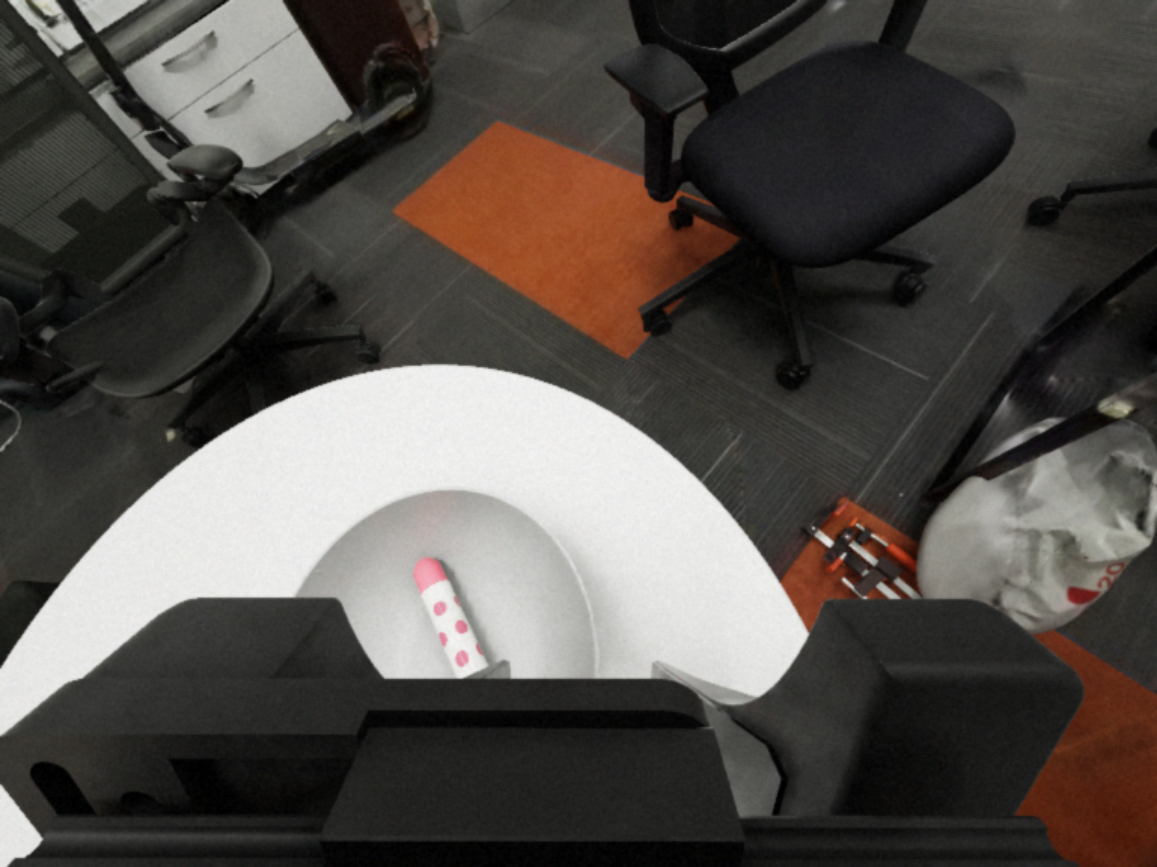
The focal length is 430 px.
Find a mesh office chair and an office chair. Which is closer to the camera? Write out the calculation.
Mesh office chair: at (148, 330), depth: about 99.7 cm
Office chair: at (915, 148), depth: about 71.0 cm
Comparison: 71.0 < 99.7
Closer: office chair
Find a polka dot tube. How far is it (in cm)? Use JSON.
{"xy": [466, 647], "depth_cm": 24.1}
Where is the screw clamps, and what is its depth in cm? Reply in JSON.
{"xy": [885, 566], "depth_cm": 84.6}
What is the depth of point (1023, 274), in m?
1.06
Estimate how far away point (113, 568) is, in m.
0.35
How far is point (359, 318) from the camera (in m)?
1.49
